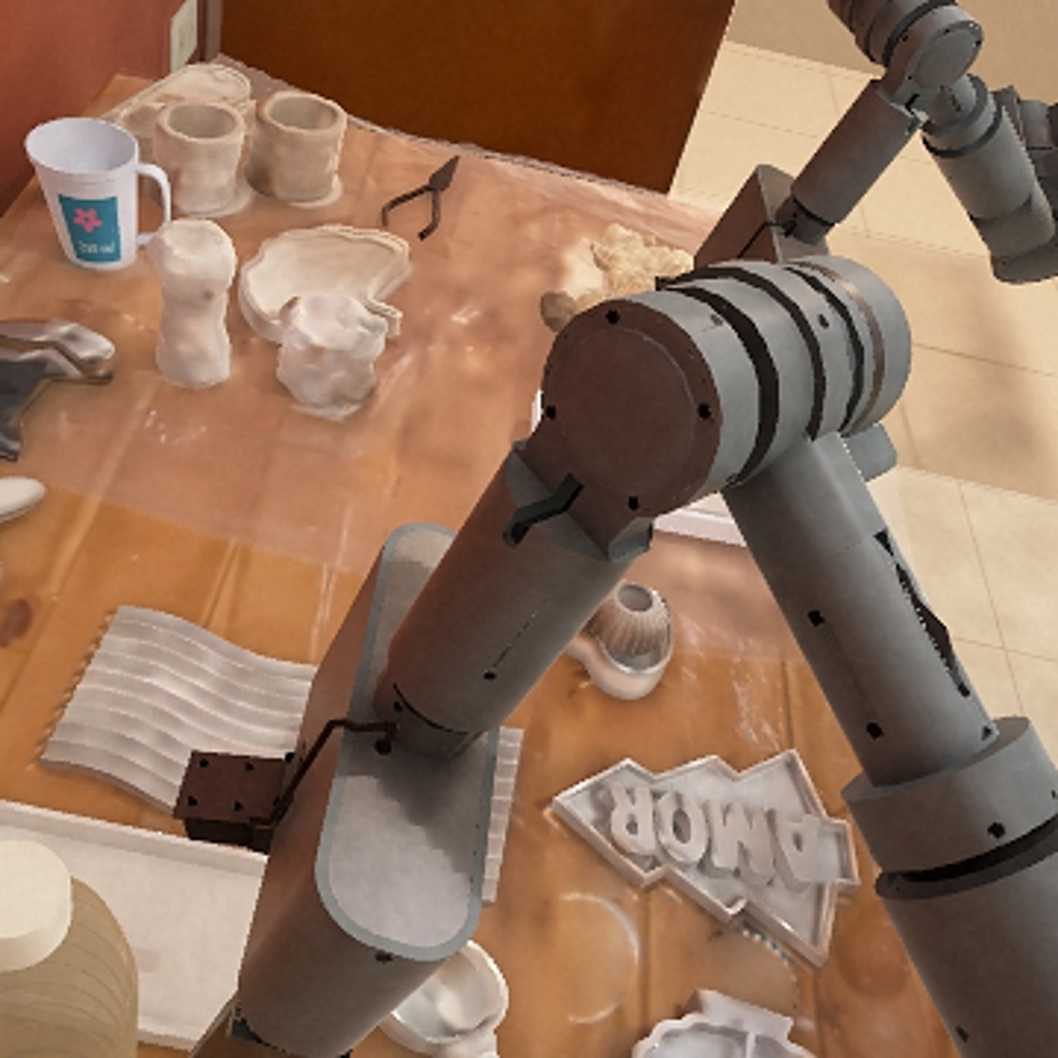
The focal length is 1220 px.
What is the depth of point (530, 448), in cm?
30.4
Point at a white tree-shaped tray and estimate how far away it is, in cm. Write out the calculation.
Position in the image: (727, 897)
Edges: (607, 770), (861, 882)
Size in the image = √((861 − 607)² + (882 − 770)²) = 278 px
Real size ≈ 15.2 cm
Distance = focal length × real size / size in the image = 1220 × 15.2 / 278 = 66.7 cm
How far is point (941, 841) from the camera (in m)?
0.274
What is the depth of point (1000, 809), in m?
0.271
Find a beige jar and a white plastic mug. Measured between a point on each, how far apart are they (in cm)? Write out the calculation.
Beige jar: at (292, 168), depth ≈ 108.6 cm
White plastic mug: at (86, 168), depth ≈ 99.7 cm
Offset in the image plane ≈ 16.2 cm
Depth offset = 108.6 − 99.7 = 8.9 cm
Straight-line distance = √(offset in the image plane² + depth offset²) = √(16.2² + 8.9²) = 18.5 cm
